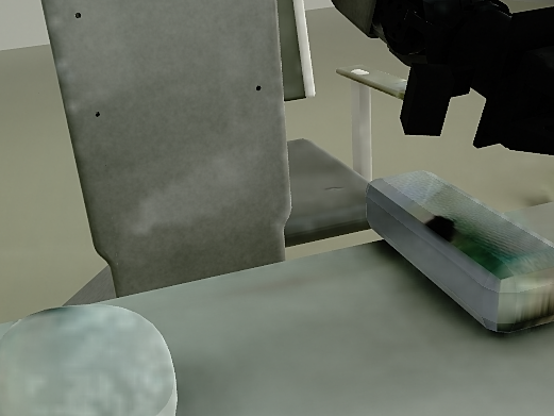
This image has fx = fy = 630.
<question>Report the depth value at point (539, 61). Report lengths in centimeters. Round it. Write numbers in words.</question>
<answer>Forty-one centimetres.</answer>
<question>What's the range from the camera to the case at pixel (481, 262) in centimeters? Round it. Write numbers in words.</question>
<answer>Twenty-seven centimetres.</answer>
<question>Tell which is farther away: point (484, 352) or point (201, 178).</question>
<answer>Point (201, 178).</answer>
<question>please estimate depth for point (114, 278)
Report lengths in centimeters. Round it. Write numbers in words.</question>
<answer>Fifty-six centimetres.</answer>
